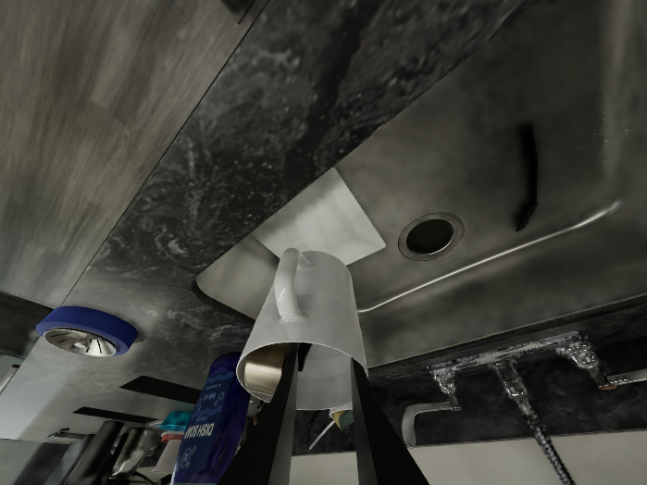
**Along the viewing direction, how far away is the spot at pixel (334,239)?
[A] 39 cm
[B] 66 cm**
A

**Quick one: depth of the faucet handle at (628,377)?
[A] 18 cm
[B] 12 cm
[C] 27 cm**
C

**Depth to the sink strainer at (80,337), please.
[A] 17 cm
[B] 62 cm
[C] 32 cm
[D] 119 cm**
C

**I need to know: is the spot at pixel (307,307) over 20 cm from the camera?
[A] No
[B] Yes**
A

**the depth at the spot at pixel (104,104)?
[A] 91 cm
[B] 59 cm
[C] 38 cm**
A

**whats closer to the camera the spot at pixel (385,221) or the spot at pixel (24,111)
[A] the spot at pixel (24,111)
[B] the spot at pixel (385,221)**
B

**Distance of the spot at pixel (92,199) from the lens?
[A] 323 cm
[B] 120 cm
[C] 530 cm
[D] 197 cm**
B

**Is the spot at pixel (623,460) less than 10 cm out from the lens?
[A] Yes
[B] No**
B

